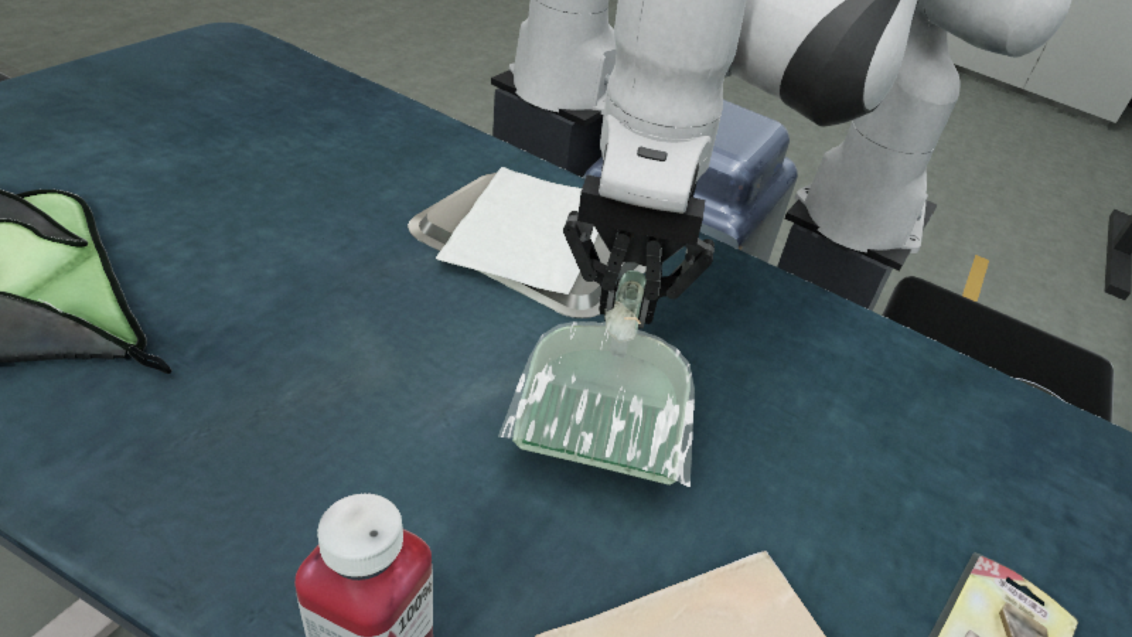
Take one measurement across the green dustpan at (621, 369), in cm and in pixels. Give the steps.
Physical size ≈ 14.4 cm
Edge pixels: (533, 349), (694, 387)
Apparent size = √((694 - 533)² + (387 - 349)²) = 165 px
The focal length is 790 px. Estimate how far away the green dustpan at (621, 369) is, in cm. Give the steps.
Depth = focal length × physical size / apparent size = 790 × 14.4 / 165 = 68.9 cm
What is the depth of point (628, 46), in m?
0.537
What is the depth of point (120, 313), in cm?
71.4
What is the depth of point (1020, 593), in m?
0.689
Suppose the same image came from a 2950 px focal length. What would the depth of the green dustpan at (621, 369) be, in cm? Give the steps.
Depth = focal length × physical size / apparent size = 2950 × 14.4 / 165 = 257.5 cm
